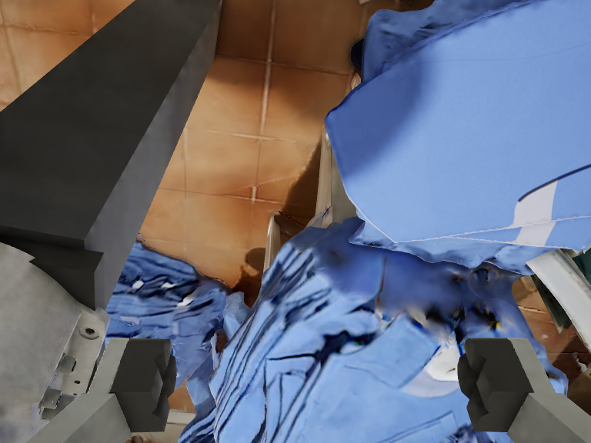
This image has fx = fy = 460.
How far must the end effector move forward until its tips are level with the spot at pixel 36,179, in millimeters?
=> 263 millimeters
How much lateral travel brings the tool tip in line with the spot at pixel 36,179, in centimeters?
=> 23 centimeters to the left
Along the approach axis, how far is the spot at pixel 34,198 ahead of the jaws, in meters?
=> 0.24 meters
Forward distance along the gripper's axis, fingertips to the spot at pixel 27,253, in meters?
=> 0.18 meters
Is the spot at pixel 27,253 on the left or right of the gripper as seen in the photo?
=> left
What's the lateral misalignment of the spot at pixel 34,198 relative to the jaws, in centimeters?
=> 22 centimeters to the left
